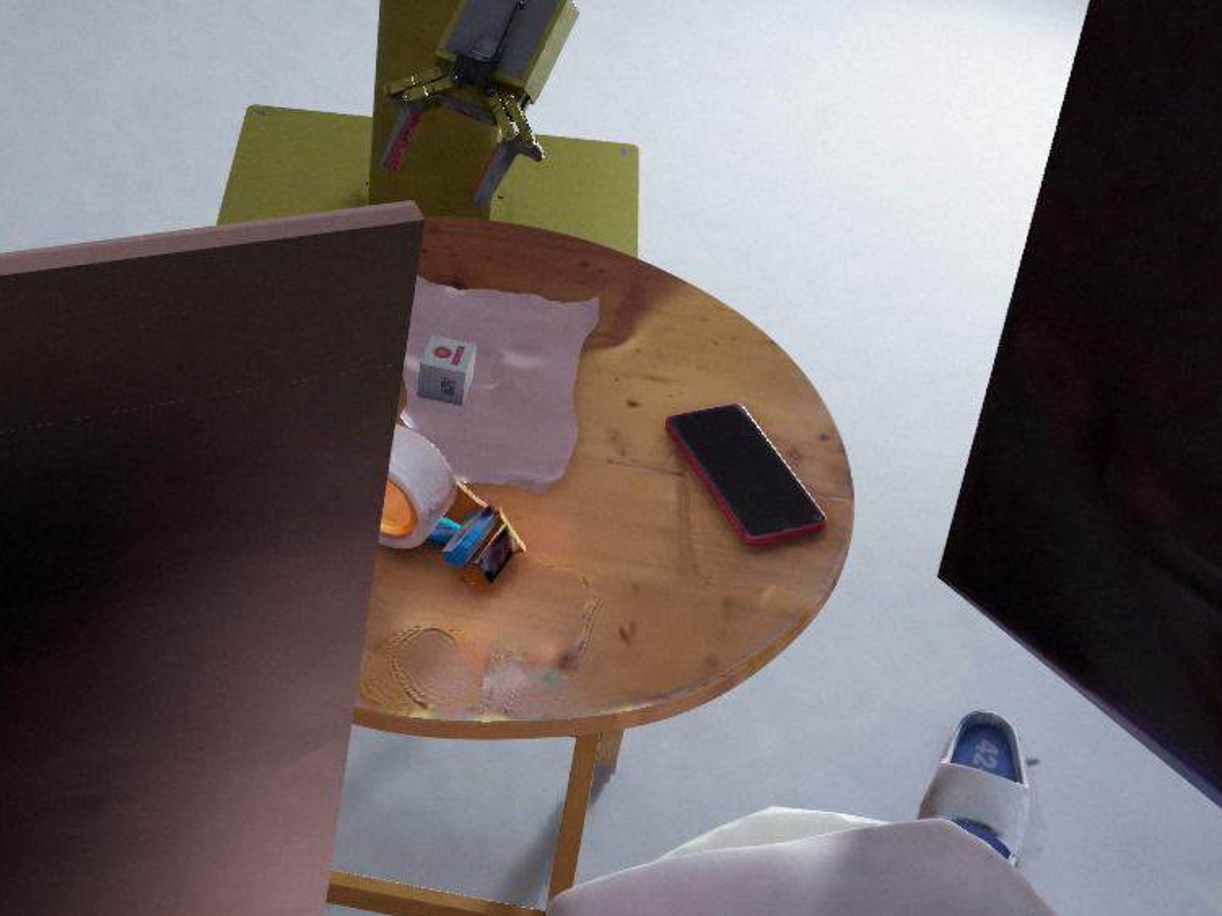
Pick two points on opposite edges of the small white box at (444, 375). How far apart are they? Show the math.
Actual span ≈ 5.6 cm
Opposite edges: (439, 401), (452, 340)
Span in the image = √((452 − 439)² + (401 − 340)²) = 62 px
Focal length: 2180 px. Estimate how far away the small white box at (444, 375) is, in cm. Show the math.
Depth = focal length × actual span ÷ span in the image = 2180 × 5.6 ÷ 62 = 196.9 cm
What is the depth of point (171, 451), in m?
0.790
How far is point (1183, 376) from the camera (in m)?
1.822
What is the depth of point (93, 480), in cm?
78.8
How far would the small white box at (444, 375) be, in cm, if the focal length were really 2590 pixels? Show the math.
Depth = focal length × actual span ÷ span in the image = 2590 × 5.6 ÷ 62 = 233.9 cm
